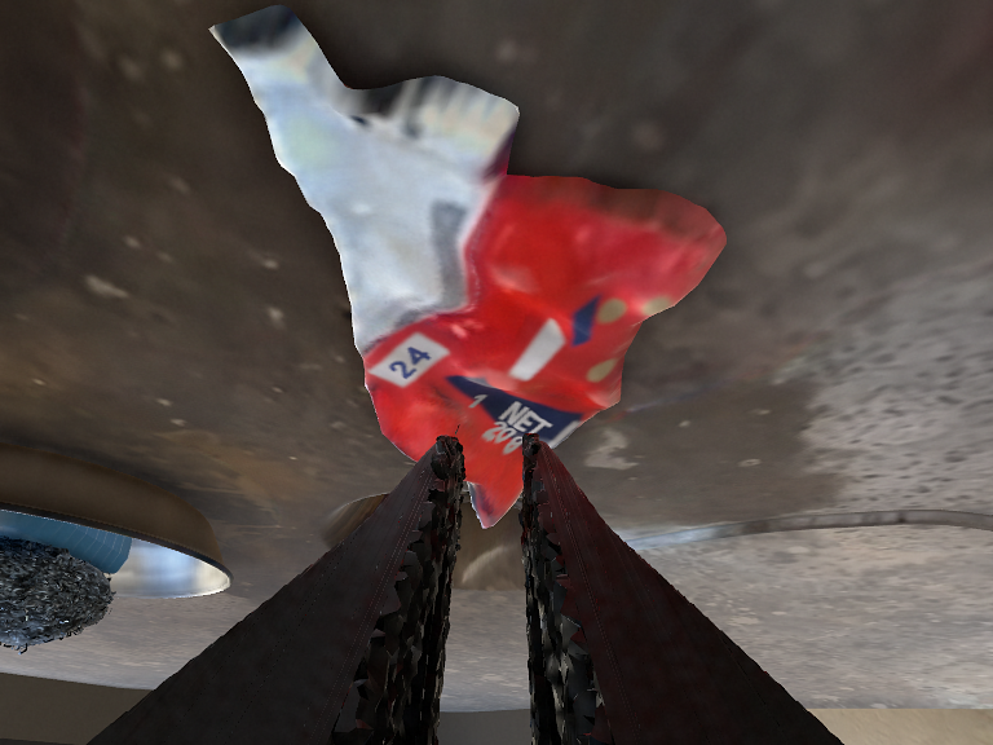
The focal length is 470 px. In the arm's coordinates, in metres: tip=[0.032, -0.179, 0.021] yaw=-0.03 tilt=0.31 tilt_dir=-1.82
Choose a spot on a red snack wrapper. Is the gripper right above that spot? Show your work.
Red snack wrapper: at (521, 348)
Spot straight below the gripper: (503, 348)
Gap right in the picture ~ 0.005 m
Gap up in the picture ~ 0.000 m
Picture right, in the arm's axes = (cos(yaw), sin(yaw)) = (cos(-0.03), sin(-0.03)) = (1.000, -0.030)
Picture up, in the arm's axes = (-sin(yaw), cos(yaw)) = (0.030, 1.000)
Move = gap right * picture right + gap up * picture up = 0.005 * (1.000, -0.030) + 0.000 * (0.030, 1.000) = (0.005, 0.000) m
New position = tip + move = (0.032, -0.179) + (0.005, 0.000) = (0.037, -0.179) m
Length of the move = sqrt(0.005**2 + 0.000**2) = 0.005 m
Lined up (within 0.02 m)? 0.005 < 0.02, so yes
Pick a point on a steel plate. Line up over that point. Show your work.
Steel plate: at (180, 556)
Spot straight below the gripper: (503, 348)
Gap right in the picture ~ -0.185 m
Gap up in the picture ~ -0.192 m
Picture right, in the arm's axes = (cos(yaw), sin(yaw)) = (cos(-0.03), sin(-0.03)) = (1.000, -0.030)
Picture up, in the arm's axes = (-sin(yaw), cos(yaw)) = (0.030, 1.000)
Move = gap right * picture right + gap up * picture up = -0.185 * (1.000, -0.030) + (-0.192) * (0.030, 1.000) = (-0.191, -0.186) m
New position = tip + move = (0.032, -0.179) + (-0.191, -0.186) = (-0.159, -0.365) m
Length of the move = sqrt((-0.191)**2 + (-0.186)**2) = 0.267 m
Lined up before the move (within 0.02 m)? 0.267 >= 0.02, so no
